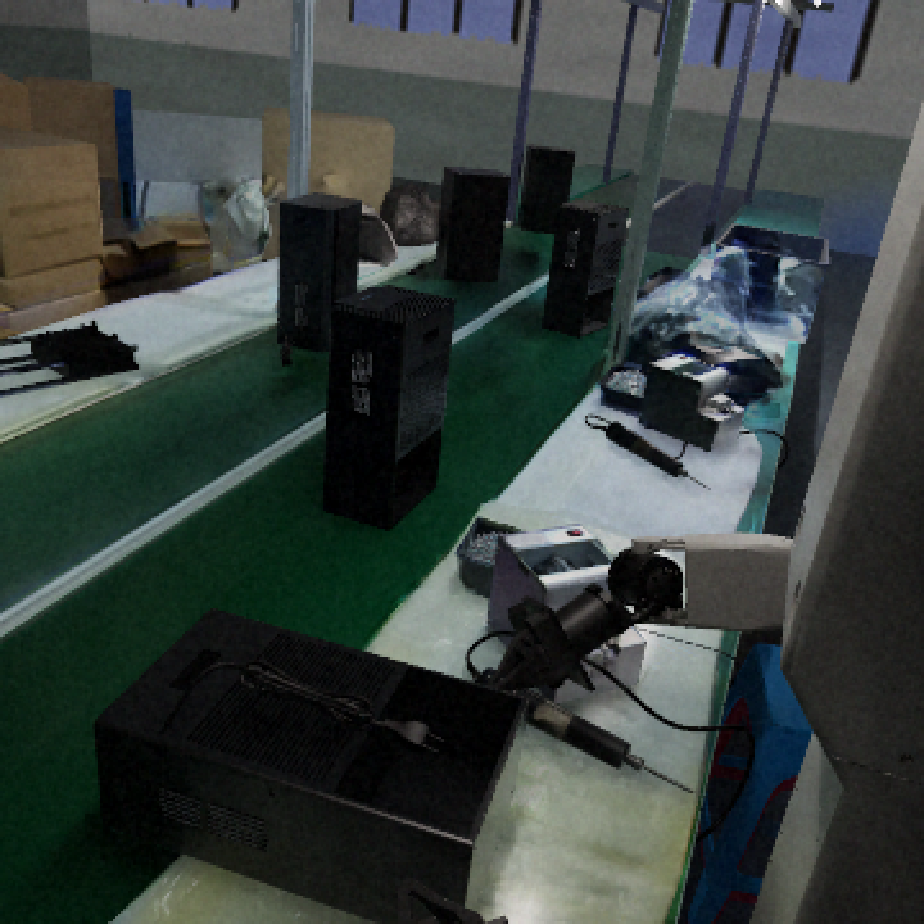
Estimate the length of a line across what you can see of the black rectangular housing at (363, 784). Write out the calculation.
True size: about 37.2 cm
Edge pixels: (105, 711), (505, 825)
Apparent size = sqrt((505 - 105)^2 + (825 - 711)^2) = 416 px
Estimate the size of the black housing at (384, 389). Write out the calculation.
True size: about 39.5 cm
Edge pixels: (371, 525), (395, 287)
Apparent size = sqrt((395 - 371)^2 + (525 - 287)^2) = 239 px
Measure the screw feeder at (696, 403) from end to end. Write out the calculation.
True size: about 21.0 cm
Edge pixels: (644, 386), (741, 418)
Apparent size = sqrt((741 - 644)^2 + (418 - 386)^2) = 102 px
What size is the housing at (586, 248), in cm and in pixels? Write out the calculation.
True size: about 37.3 cm
Edge pixels: (572, 335), (594, 202)
Apparent size = sqrt((594 - 572)^2 + (335 - 202)^2) = 135 px
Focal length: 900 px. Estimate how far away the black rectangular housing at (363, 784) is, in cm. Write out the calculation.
Distance from the camera = focal length * true size / apparent size = 900 * 37.2 / 416 = 80.5 cm
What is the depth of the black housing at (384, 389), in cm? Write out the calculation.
Distance from the camera = focal length * true size / apparent size = 900 * 39.5 / 239 = 148.7 cm
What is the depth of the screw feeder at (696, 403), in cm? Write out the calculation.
Distance from the camera = focal length * true size / apparent size = 900 * 21.0 / 102 = 185.3 cm
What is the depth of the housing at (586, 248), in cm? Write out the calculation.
Distance from the camera = focal length * true size / apparent size = 900 * 37.3 / 135 = 248.7 cm
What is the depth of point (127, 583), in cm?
127.7
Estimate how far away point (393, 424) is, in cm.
140.6
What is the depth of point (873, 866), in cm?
59.9
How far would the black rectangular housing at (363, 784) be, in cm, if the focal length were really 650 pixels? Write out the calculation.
Distance from the camera = focal length * true size / apparent size = 650 * 37.2 / 416 = 58.1 cm
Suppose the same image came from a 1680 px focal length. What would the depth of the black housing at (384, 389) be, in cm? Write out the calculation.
Distance from the camera = focal length * true size / apparent size = 1680 * 39.5 / 239 = 277.7 cm
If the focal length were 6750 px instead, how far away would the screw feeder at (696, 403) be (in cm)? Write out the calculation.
Distance from the camera = focal length * true size / apparent size = 6750 * 21.0 / 102 = 1389.7 cm
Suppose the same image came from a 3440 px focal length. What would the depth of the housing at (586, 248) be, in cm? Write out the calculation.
Distance from the camera = focal length * true size / apparent size = 3440 * 37.3 / 135 = 950.5 cm
